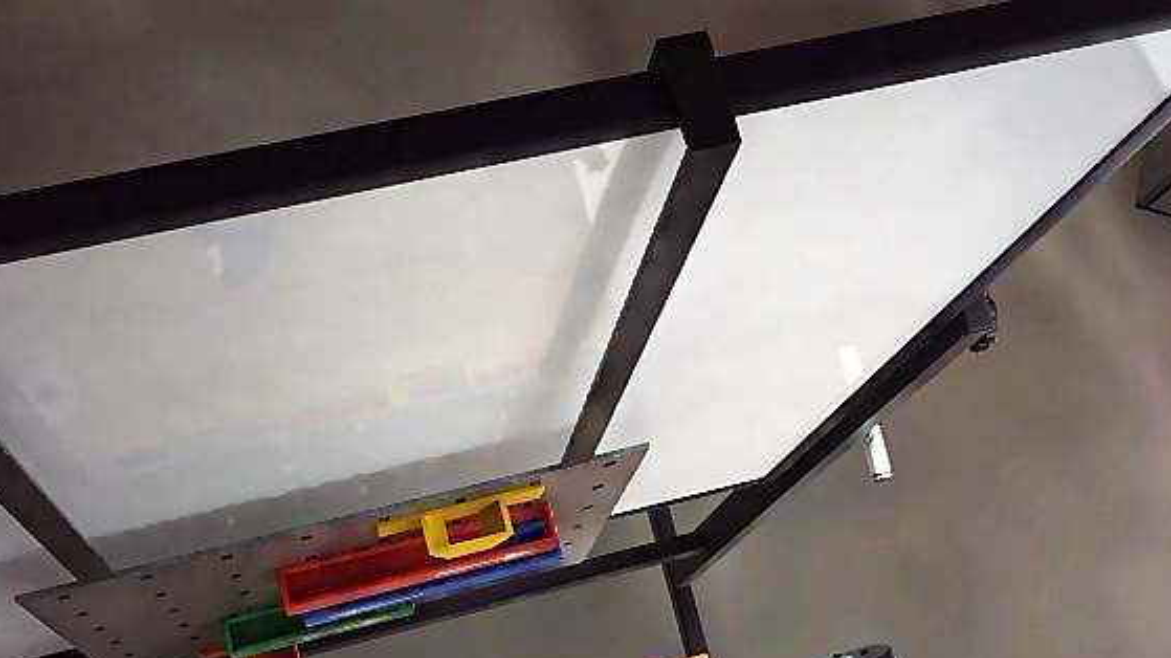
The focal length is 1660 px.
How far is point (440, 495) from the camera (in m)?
1.041
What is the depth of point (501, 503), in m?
1.068
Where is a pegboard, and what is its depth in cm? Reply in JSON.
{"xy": [118, 621], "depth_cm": 113.1}
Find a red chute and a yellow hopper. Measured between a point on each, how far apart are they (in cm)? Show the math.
Red chute: pixel (367, 575), depth ≈ 113.0 cm
Yellow hopper: pixel (495, 510), depth ≈ 107.4 cm
Gap in the image plane ≈ 10.2 cm
Depth gap = 113.0 - 107.4 = 5.6 cm
Total distance = √(gap in the image plane² + depth gap²) = √(10.2² + 5.6²) = 11.6 cm
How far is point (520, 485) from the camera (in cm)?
106.7
